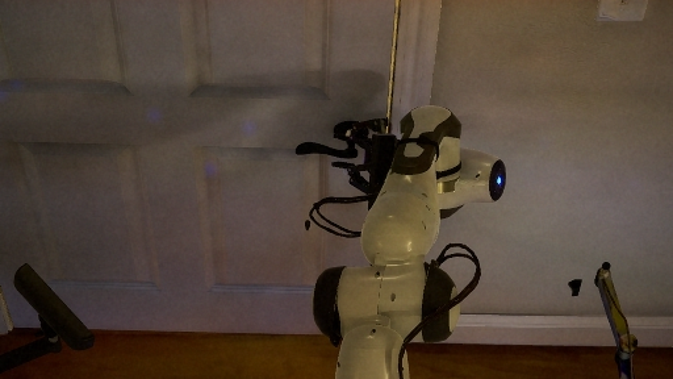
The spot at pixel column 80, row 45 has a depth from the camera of three hundred fourteen centimetres.
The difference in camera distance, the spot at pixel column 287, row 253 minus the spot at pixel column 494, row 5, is seventy-seven centimetres.
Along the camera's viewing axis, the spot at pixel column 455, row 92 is three hundred twenty-six centimetres out.
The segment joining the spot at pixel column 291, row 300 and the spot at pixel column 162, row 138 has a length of seventy-two centimetres.
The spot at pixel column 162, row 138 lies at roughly three hundred forty centimetres from the camera.
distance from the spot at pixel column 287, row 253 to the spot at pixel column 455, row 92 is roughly sixty-nine centimetres
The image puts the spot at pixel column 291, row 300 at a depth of four hundred centimetres.
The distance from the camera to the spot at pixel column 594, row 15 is three hundred five centimetres.
